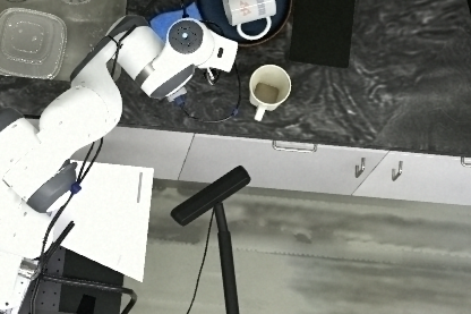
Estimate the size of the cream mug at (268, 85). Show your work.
True size ≈ 10.8 cm
Edges: (250, 101), (286, 71)
Apparent size = √((286 - 250)² + (101 - 71)²) = 47 px
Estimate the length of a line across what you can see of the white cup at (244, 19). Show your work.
True size ≈ 9.7 cm
Edges: (227, 19), (270, 19)
Apparent size = 270 - 227 = 43 px
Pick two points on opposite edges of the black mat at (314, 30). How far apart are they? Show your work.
True size ≈ 13.5 cm
Edges: (292, 28), (351, 34)
Apparent size = √((351 - 292)² + (34 - 28)²) = 59 px
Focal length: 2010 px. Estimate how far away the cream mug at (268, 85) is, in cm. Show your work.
Depth = focal length · true size / apparent size = 2010 · 10.8 / 47 = 461.9 cm
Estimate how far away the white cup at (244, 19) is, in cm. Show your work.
Depth = focal length · true size / apparent size = 2010 · 9.7 / 43 = 453.4 cm
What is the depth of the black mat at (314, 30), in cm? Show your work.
Depth = focal length · true size / apparent size = 2010 · 13.5 / 59 = 459.9 cm
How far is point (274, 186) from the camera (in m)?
5.20
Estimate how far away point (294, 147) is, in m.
4.71
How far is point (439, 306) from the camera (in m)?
5.33
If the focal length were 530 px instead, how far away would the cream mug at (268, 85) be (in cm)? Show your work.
Depth = focal length · true size / apparent size = 530 · 10.8 / 47 = 121.8 cm
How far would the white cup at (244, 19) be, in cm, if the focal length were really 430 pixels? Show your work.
Depth = focal length · true size / apparent size = 430 · 9.7 / 43 = 97.0 cm
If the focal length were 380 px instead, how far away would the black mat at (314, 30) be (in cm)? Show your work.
Depth = focal length · true size / apparent size = 380 · 13.5 / 59 = 86.9 cm
